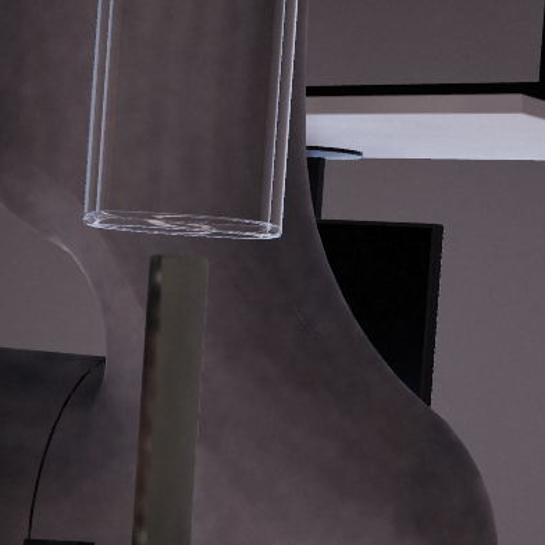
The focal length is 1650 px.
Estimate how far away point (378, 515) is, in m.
0.468
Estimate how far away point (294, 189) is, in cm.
51.4
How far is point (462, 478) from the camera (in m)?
0.490
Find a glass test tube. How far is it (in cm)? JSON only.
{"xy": [230, 7], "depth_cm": 14.3}
